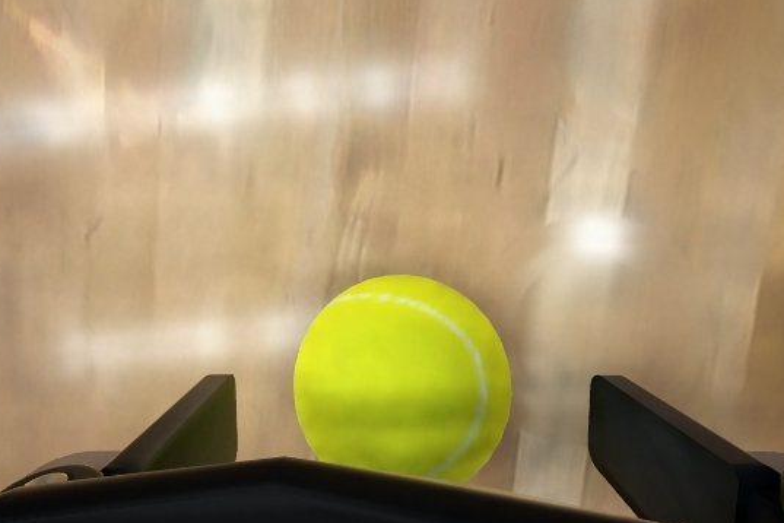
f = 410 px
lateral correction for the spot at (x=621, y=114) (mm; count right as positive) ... 77
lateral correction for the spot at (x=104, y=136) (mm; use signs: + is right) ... -107
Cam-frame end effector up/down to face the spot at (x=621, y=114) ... up
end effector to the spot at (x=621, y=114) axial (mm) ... 46
